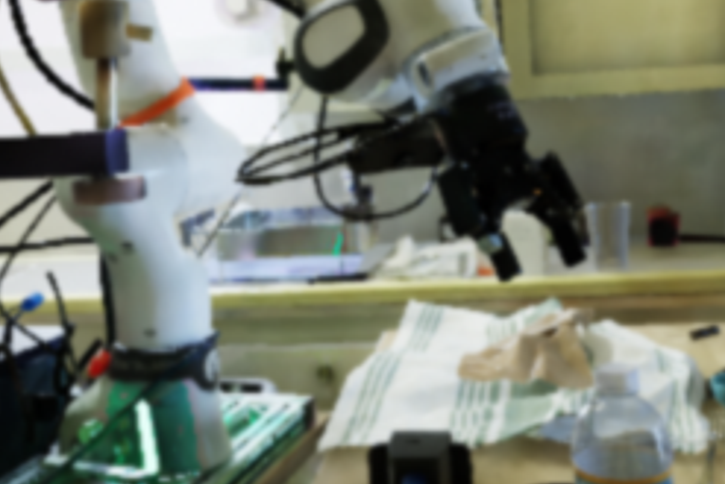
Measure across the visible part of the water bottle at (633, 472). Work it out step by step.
Real size ~ 6.0 cm
Opposite edges: (575, 477), (671, 470)
Apparent size = sqrt((671 - 575)**2 + (477 - 470)**2) = 96 px
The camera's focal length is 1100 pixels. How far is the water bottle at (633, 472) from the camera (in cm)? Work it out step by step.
Distance = focal length * real size / apparent size = 1100 * 6.0 / 96 = 68.8 cm
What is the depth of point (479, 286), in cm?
203.3
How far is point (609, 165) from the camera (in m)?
2.538
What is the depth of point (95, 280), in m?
2.387
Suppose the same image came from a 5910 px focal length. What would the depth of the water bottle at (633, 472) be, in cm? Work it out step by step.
Distance = focal length * real size / apparent size = 5910 * 6.0 / 96 = 369.4 cm
